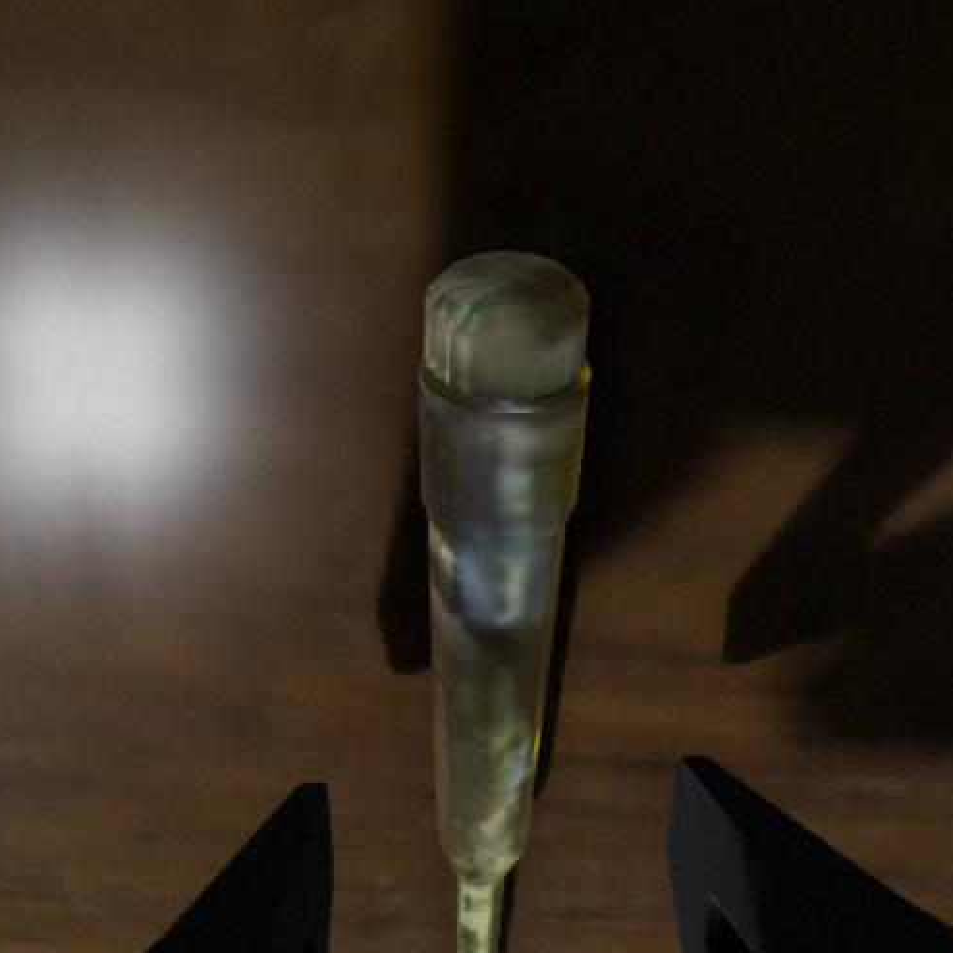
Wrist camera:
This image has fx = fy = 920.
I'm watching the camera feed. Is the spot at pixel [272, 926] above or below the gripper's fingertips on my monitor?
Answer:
below
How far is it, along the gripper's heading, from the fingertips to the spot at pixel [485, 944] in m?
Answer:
approximately 0.019 m
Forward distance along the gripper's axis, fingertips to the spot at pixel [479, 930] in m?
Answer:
approximately 0.018 m
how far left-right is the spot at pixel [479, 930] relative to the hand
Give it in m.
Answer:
0.001 m left
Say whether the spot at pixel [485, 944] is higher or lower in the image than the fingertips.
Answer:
lower
